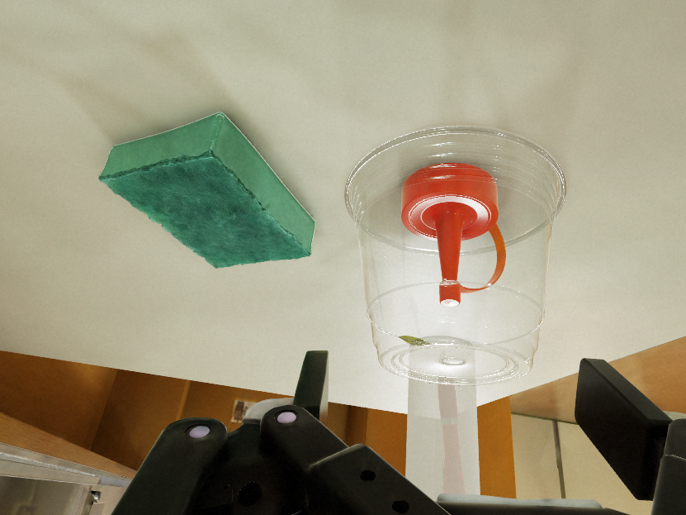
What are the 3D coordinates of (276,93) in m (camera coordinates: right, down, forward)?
(-0.024, -0.059, 0.170)

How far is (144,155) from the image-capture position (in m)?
0.191

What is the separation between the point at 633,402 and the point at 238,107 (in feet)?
0.518

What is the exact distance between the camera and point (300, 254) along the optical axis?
0.233m

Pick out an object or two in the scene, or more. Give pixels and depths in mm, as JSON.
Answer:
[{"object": "green sponge", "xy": [219, 211], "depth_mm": 205}, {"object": "clear container", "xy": [421, 212], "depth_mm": 172}]

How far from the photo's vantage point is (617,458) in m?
0.131

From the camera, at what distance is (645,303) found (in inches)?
11.44

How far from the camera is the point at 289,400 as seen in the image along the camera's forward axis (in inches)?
5.07

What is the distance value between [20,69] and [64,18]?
0.036 m

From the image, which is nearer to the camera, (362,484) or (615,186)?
(362,484)

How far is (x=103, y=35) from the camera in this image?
156mm

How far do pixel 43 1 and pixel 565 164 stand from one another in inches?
7.55

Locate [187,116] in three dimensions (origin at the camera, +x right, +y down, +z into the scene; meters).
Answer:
(-0.061, -0.056, 0.185)

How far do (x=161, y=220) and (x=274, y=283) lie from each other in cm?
11.1

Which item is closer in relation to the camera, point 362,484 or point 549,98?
point 362,484

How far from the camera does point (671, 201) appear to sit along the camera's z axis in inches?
7.93

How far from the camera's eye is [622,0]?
0.417 feet
